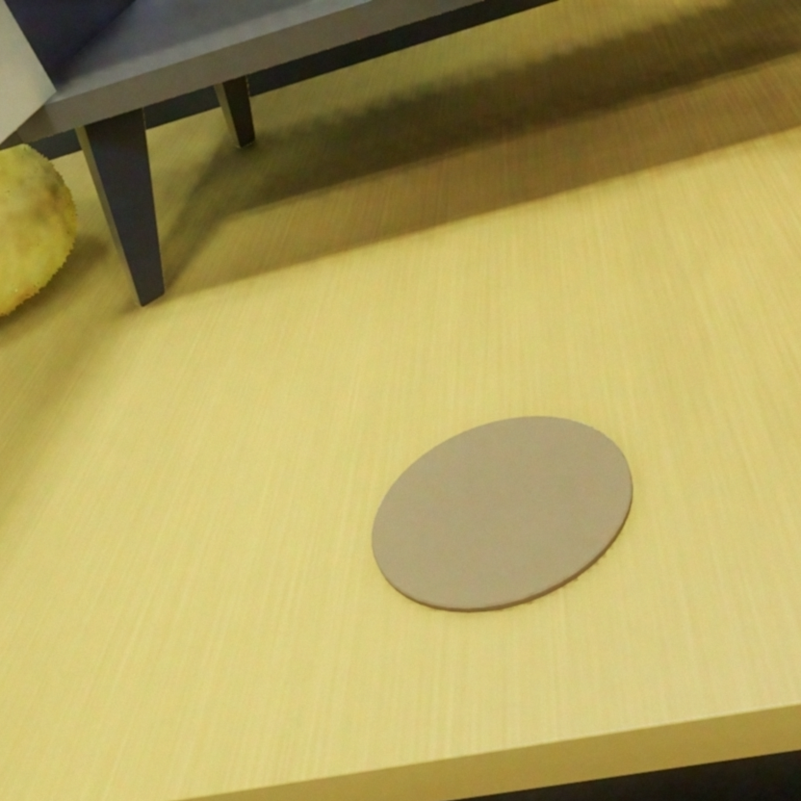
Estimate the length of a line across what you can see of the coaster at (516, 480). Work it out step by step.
True size ≈ 10.5 cm
Edge pixels: (375, 562), (629, 466)
Apparent size = √((629 − 375)² + (562 − 466)²) = 272 px
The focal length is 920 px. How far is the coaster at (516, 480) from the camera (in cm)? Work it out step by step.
Depth = focal length × true size / apparent size = 920 × 10.5 / 272 = 35.5 cm
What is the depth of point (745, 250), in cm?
45.0
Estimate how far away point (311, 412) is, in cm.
45.5
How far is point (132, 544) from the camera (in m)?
0.417
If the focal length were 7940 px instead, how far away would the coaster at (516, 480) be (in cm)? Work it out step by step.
Depth = focal length × true size / apparent size = 7940 × 10.5 / 272 = 306.5 cm
